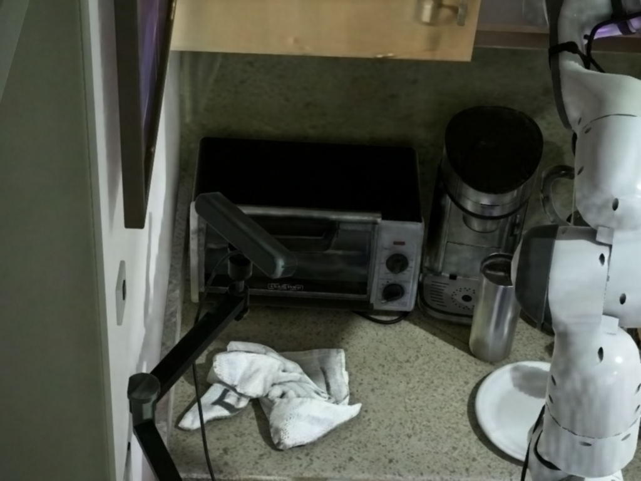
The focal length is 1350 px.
<question>From where this photo was taken, how far away is the steel tumbler at pixel (495,282) in feet? Leave out the unit.</question>
<answer>7.5</answer>
<question>From where this photo was taken, how far away is the coffee maker drip tray at pixel (472,284) in feet? Leave out the unit.</question>
<answer>7.9</answer>
<question>From where this photo was taken, how far away is the crumpled white cloth at pixel (310,388) in feet? Leave out the unit.</question>
<answer>7.1</answer>
<question>From where this photo was taken, how far away is pixel (471,171) in feet? Leave out the unit.</question>
<answer>7.2</answer>
<question>From where this photo was taken, how far away is pixel (216,170) in feet? Leave out the unit.</question>
<answer>7.6</answer>
<question>From where this photo was taken, how far away is pixel (413,182) in feet? Leave out the unit.</question>
<answer>7.6</answer>
